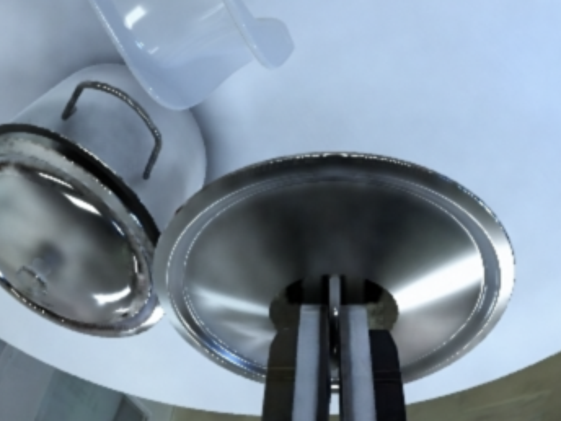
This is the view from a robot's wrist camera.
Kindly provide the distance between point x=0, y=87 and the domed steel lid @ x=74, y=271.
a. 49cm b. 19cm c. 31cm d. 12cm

d

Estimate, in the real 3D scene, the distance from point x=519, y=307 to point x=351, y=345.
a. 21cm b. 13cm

a

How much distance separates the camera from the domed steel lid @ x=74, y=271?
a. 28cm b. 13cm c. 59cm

b

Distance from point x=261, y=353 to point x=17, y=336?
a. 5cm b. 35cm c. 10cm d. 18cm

b

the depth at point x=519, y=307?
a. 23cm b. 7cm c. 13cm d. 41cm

a

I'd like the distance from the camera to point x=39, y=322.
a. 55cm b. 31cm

b

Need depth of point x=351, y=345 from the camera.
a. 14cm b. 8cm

b

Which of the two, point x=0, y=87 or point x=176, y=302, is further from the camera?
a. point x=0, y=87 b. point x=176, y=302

a

